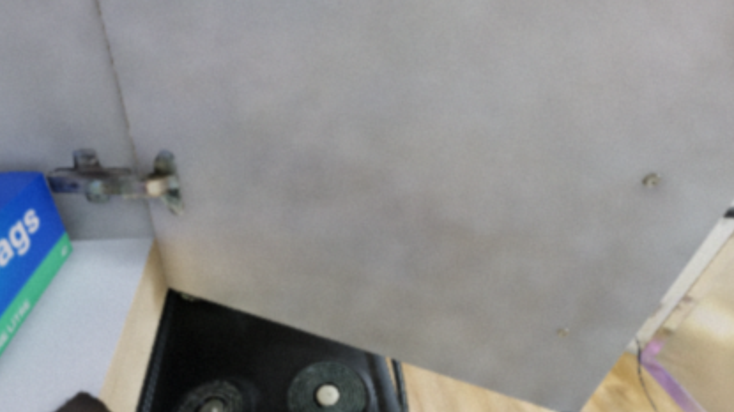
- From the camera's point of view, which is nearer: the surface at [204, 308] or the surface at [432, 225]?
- the surface at [432, 225]
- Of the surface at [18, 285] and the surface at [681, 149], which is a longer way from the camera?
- the surface at [18, 285]
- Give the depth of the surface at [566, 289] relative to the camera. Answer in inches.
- 11.0 in
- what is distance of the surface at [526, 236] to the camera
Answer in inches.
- 10.5 in
